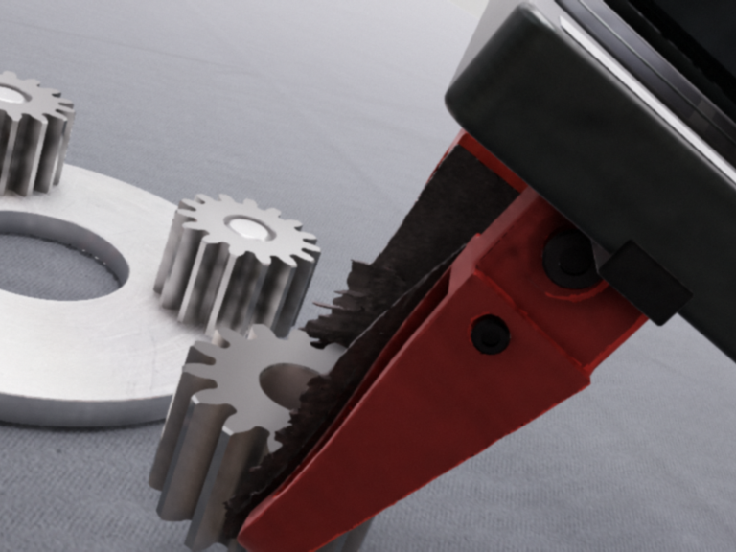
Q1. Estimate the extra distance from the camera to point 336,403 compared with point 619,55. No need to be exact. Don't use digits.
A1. three centimetres

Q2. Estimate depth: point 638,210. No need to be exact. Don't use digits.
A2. nine centimetres

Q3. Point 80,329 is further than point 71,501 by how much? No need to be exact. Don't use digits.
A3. four centimetres

